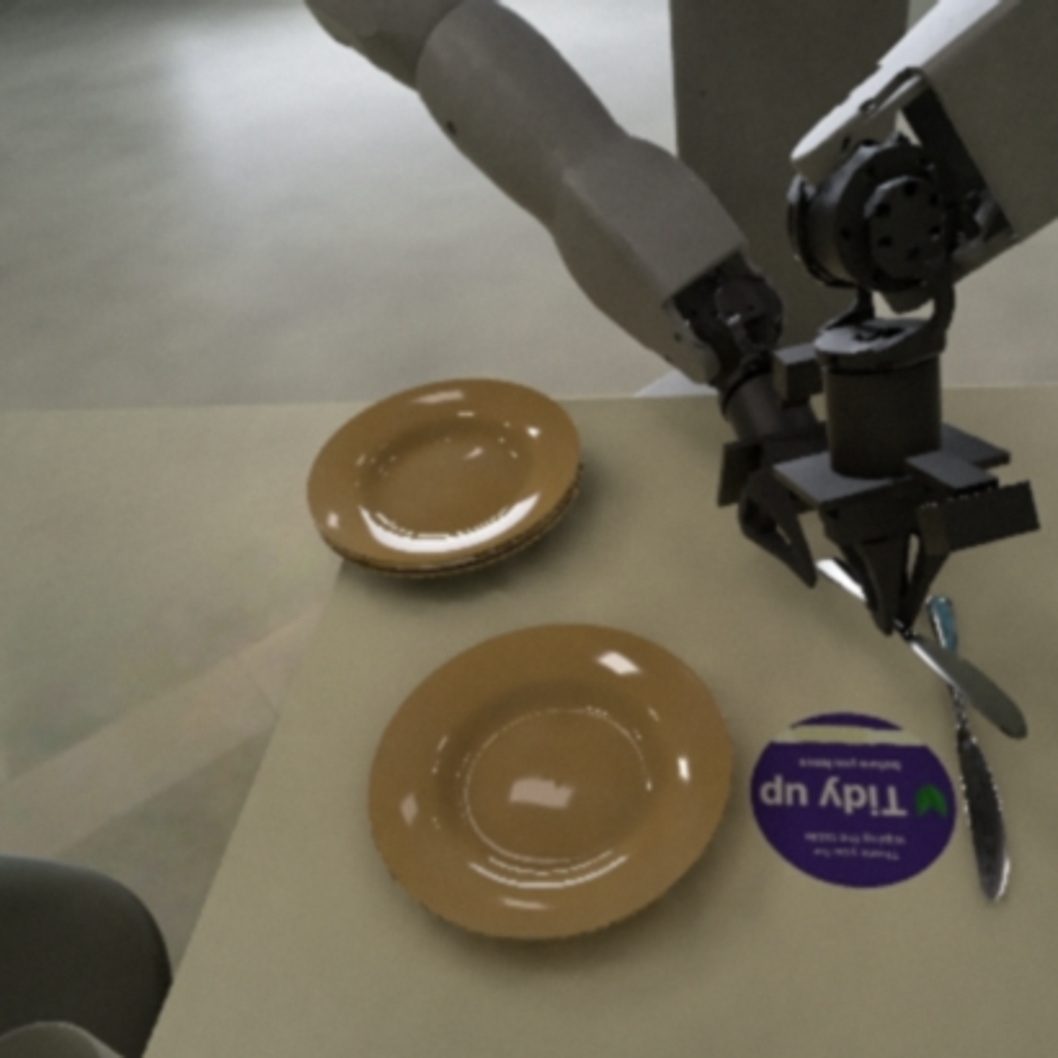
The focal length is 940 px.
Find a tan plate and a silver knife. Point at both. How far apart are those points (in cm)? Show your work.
Tan plate: pixel (610, 783), depth ≈ 58.8 cm
Silver knife: pixel (966, 677), depth ≈ 47.8 cm
Offset in the image plane ≈ 19.5 cm
Depth offset = 58.8 − 47.8 = 11.0 cm
Distance = √(offset in the image plane² + depth offset²) = √(19.5² + 11.0²) = 22.4 cm
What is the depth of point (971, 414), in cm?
79.7
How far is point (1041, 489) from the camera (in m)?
0.728
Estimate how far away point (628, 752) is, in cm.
60.4
